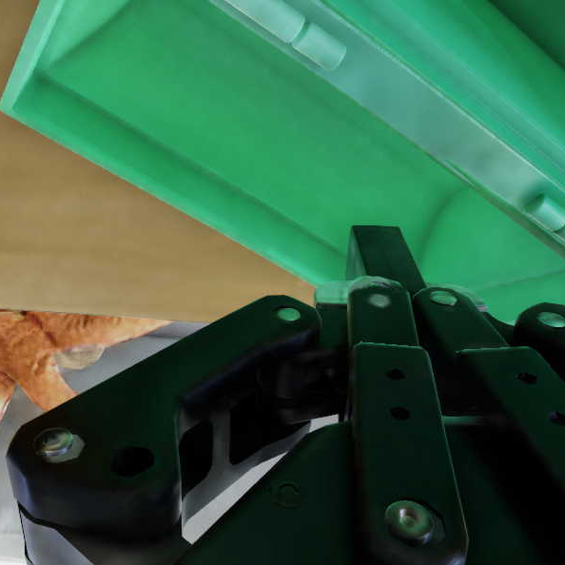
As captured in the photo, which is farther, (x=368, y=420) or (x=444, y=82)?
(x=444, y=82)

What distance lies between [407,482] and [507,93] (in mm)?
81

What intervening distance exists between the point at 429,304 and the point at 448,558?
61 mm

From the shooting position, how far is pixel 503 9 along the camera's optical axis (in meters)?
0.159

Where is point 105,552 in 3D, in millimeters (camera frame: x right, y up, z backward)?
(-22, -33, -80)

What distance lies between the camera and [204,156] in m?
0.175

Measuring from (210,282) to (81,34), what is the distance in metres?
0.110

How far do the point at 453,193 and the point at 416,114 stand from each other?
0.298 feet

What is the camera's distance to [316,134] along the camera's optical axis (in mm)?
186

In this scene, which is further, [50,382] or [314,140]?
[50,382]

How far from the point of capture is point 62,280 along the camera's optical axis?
24.8cm

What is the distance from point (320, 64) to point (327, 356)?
1.98 inches

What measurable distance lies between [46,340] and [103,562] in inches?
32.01

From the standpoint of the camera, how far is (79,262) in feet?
0.786

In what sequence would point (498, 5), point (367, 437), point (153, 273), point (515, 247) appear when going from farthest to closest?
point (153, 273) > point (515, 247) > point (498, 5) > point (367, 437)

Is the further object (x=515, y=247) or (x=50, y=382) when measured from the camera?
(x=50, y=382)

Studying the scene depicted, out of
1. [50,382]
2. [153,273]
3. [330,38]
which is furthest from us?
[50,382]

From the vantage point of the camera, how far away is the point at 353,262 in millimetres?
158

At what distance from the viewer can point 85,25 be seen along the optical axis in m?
0.150

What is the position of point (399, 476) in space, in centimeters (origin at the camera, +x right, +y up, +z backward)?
(1.4, -2.3, -7.7)

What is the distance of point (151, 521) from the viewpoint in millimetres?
80

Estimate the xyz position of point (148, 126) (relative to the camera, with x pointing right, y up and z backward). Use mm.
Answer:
(-35, 41, -168)

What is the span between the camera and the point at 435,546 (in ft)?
0.225
